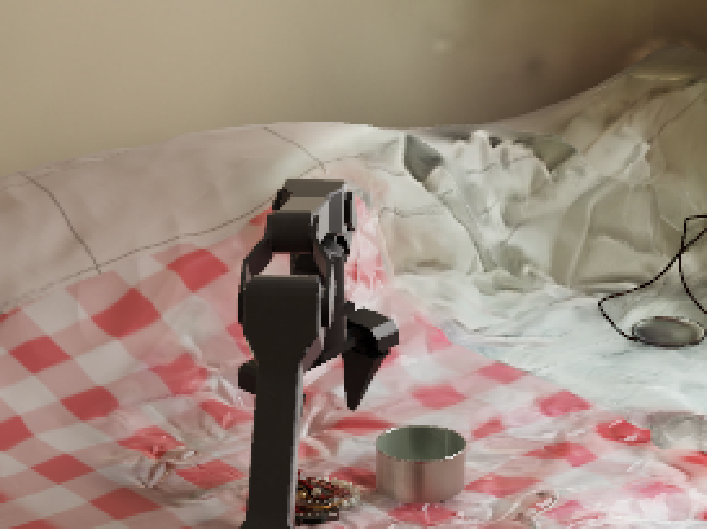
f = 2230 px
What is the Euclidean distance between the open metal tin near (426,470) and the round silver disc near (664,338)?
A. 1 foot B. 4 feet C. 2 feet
C
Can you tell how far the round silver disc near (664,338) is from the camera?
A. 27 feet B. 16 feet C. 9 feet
C
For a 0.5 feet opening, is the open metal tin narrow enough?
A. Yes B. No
A
